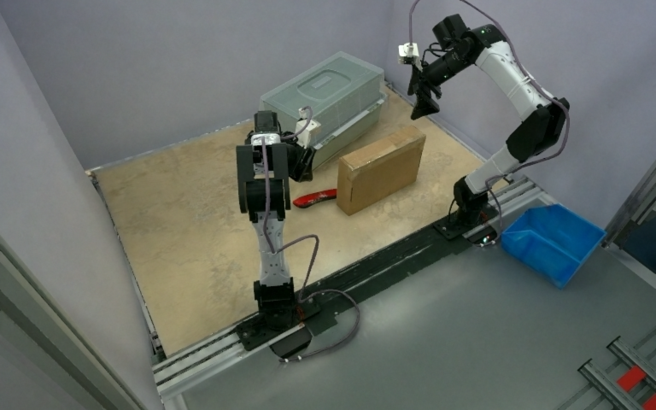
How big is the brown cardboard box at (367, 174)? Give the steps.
Real size ≈ 28.5 cm
Edge pixels: (336, 191), (423, 147)
Apparent size = √((423 − 336)² + (191 − 147)²) = 97 px
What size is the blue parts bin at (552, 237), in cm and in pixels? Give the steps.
Real size ≈ 18.4 cm
Edge pixels: (529, 268), (570, 210)
Apparent size = √((570 − 529)² + (268 − 210)²) = 71 px
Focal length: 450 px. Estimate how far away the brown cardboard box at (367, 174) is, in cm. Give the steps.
Depth = focal length × real size ÷ apparent size = 450 × 28.5 ÷ 97 = 132.2 cm
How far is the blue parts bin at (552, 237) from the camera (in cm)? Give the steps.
Depth = focal length × real size ÷ apparent size = 450 × 18.4 ÷ 71 = 116.6 cm
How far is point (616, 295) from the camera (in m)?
1.136
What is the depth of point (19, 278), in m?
0.277
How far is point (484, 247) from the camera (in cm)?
123.3
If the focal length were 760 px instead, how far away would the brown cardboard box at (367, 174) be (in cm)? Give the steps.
Depth = focal length × real size ÷ apparent size = 760 × 28.5 ÷ 97 = 223.3 cm
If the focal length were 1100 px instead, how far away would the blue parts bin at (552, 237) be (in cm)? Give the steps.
Depth = focal length × real size ÷ apparent size = 1100 × 18.4 ÷ 71 = 285.1 cm
